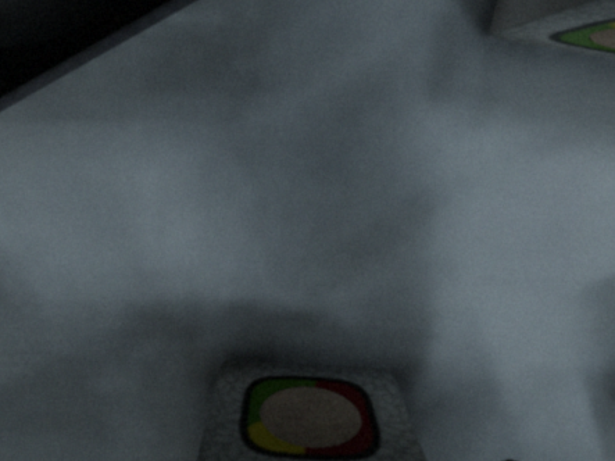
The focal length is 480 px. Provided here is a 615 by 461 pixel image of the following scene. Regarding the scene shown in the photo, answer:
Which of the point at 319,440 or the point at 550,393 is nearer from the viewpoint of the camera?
the point at 319,440

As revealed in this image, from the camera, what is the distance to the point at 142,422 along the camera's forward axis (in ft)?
0.344

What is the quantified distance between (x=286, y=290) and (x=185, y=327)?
0.023m

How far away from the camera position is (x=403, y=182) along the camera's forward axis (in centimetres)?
9.4

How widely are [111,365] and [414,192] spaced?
0.240ft

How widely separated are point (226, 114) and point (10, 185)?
0.044 metres

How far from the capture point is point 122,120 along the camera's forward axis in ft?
0.293

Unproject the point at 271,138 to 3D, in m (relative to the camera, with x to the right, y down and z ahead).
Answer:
(-0.007, -0.017, 0.091)

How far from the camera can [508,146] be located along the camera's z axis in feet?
0.307

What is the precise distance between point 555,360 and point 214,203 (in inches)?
3.15

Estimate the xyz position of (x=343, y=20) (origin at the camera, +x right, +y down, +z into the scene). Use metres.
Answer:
(0.006, -0.035, 0.087)

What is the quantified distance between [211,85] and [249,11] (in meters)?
0.013

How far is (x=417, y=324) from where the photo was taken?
102 millimetres

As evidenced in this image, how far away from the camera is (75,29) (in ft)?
0.305

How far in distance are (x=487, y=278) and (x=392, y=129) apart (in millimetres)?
36

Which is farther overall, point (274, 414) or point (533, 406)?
point (533, 406)

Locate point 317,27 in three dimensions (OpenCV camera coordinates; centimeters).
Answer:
(0.1, -3.4, 8.7)

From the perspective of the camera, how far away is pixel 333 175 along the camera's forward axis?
93 millimetres

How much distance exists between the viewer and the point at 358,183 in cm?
9.4

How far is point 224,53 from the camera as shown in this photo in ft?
0.287
